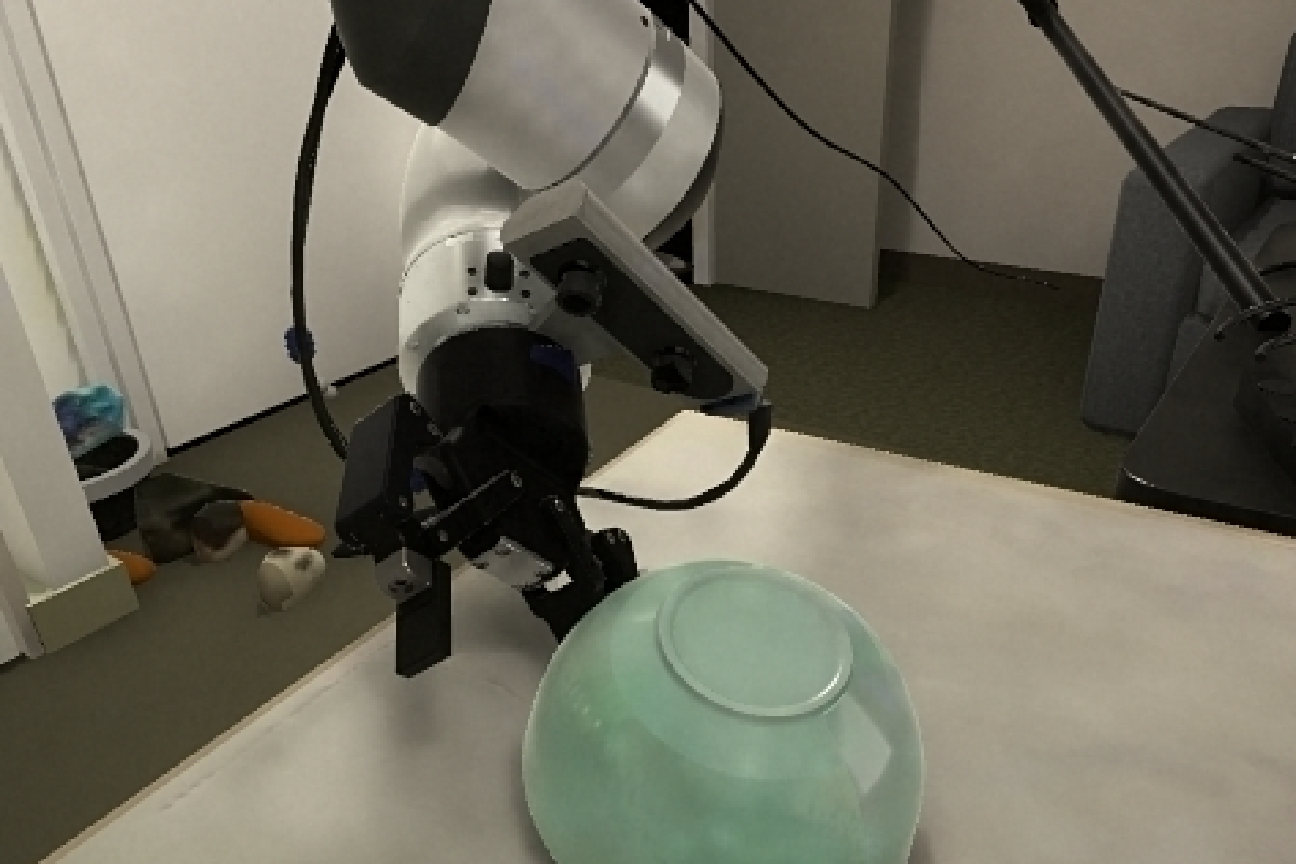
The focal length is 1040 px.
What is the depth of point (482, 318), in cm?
45.2
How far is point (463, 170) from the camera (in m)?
0.494
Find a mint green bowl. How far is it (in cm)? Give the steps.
Pixel: (777, 731)
Opposite edges: (533, 710), (921, 806)
Span in the image = √((921 − 533)² + (806 − 710)²) = 400 px
True span ≈ 13.4 cm
Distance = focal length × true span / span in the image = 1040 × 13.4 / 400 = 34.8 cm
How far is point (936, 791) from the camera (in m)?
0.405
